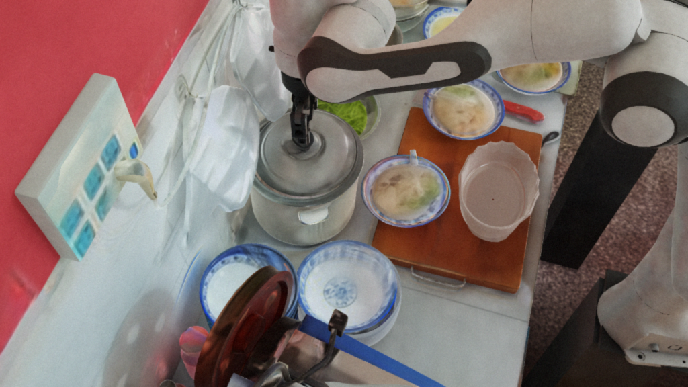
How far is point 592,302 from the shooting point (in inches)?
53.77

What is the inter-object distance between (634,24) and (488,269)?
64.9cm

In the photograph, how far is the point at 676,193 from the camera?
0.969 meters

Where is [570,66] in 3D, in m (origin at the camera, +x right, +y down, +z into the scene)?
(0.526, -0.296, 1.595)

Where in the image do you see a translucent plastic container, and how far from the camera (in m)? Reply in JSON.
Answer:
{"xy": [500, 161], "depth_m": 1.465}

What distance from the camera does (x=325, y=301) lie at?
1.235 m

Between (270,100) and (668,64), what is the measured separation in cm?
65.8

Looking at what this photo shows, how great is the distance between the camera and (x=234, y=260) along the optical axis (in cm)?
125.3

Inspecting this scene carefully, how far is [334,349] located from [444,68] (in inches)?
15.57

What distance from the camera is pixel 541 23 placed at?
2.615 feet

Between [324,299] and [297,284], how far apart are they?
0.201 ft

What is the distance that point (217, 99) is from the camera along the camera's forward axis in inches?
42.16

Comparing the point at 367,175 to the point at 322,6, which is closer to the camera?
the point at 322,6

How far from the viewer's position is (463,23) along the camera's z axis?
2.723ft

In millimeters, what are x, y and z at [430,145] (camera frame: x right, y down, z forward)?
(188, -105, 1495)

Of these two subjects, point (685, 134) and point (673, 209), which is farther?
point (673, 209)

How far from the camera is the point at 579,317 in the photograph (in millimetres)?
1439

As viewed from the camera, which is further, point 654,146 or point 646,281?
point 646,281
